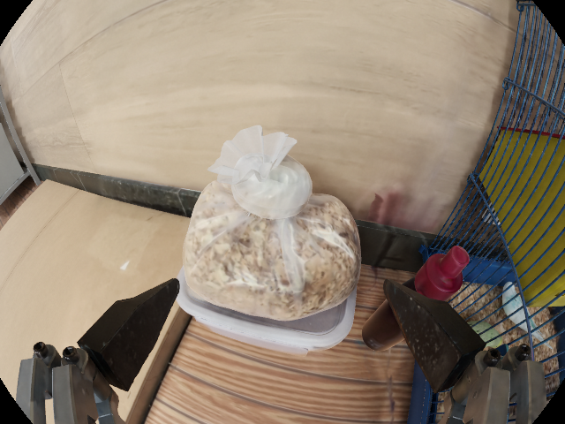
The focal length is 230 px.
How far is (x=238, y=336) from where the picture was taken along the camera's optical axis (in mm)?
267

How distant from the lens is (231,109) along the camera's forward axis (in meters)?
0.305

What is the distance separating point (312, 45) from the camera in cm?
21.7

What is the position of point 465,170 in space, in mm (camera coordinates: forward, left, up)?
(256, -274, 61)

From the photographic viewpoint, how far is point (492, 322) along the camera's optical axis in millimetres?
285

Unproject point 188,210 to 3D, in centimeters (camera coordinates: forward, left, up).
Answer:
(47.6, 21.1, 0.3)

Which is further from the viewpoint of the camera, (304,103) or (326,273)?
(304,103)

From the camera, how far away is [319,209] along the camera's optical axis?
25.8 cm

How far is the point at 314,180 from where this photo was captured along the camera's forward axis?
35.3cm

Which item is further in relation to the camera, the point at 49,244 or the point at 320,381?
the point at 49,244

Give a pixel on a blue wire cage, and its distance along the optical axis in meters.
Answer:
(485, 274), 0.340 meters

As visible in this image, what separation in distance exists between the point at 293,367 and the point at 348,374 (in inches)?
3.53

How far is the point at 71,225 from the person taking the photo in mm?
459

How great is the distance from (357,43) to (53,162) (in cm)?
114.0

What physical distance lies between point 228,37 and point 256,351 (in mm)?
466

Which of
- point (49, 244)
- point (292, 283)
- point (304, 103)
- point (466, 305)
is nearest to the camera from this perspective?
point (292, 283)

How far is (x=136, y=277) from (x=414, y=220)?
0.527 metres

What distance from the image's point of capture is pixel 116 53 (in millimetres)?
260
